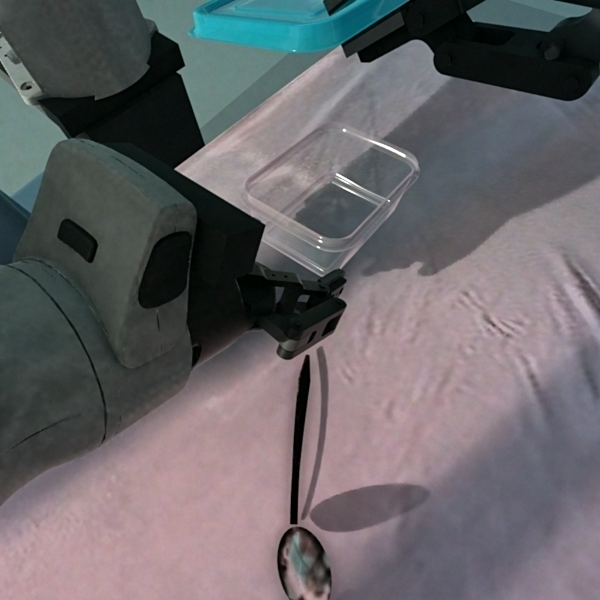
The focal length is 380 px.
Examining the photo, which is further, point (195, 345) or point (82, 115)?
point (82, 115)

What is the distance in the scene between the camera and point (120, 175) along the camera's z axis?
138 mm

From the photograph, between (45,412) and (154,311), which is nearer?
(45,412)

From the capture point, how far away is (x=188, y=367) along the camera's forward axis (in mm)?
183

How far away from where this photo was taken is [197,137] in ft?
1.838

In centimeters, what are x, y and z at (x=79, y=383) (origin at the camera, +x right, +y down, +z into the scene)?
(-7.9, 3.0, 13.6)

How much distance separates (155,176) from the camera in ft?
0.478

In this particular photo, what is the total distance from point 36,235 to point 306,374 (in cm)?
19.8

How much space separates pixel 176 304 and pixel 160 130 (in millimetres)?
436

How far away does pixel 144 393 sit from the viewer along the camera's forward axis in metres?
0.162

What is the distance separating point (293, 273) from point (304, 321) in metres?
0.046

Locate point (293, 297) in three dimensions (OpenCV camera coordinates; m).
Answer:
(-0.005, -0.001, 0.264)

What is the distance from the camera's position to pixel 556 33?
0.135m

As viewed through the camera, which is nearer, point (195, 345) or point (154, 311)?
point (154, 311)

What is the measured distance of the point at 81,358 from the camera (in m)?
0.137

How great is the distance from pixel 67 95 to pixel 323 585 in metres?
0.526

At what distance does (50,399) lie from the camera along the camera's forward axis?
131 millimetres
